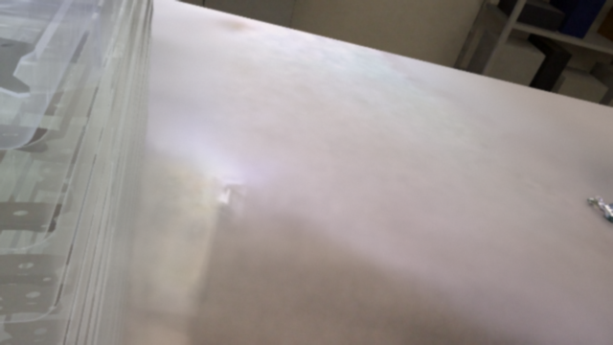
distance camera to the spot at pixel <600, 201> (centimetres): 56.1
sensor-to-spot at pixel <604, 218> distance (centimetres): 53.8
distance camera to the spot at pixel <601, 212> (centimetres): 54.1
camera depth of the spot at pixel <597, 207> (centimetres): 55.0
